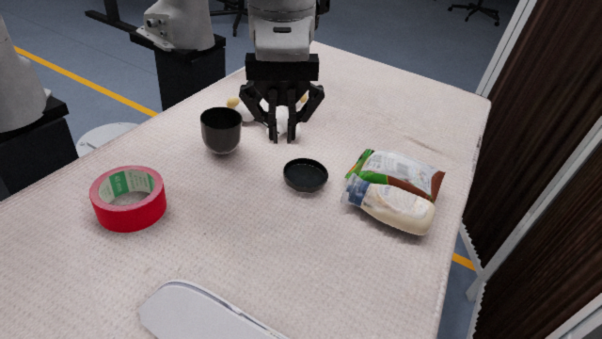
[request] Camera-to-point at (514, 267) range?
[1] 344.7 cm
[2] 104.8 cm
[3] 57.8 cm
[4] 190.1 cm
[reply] 2
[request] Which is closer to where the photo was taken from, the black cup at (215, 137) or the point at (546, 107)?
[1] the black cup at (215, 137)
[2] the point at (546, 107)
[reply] 1
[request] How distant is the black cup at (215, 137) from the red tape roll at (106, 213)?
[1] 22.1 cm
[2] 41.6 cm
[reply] 1
